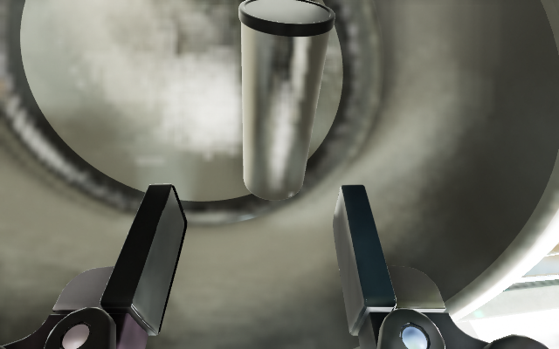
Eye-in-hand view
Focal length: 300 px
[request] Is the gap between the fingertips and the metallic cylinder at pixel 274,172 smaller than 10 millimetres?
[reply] no
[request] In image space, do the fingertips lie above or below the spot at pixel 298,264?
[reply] above
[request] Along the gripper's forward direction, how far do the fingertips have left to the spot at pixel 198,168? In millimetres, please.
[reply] 52 millimetres
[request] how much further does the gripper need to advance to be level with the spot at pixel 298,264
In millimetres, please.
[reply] 11 millimetres
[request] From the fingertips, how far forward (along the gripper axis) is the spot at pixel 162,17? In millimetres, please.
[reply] 53 millimetres
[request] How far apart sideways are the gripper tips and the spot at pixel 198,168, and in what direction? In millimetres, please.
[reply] left 38 millimetres
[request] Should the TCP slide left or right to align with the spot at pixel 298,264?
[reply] right
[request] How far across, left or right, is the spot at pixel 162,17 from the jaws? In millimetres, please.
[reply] left 37 millimetres
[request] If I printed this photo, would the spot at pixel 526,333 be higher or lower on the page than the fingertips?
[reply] lower
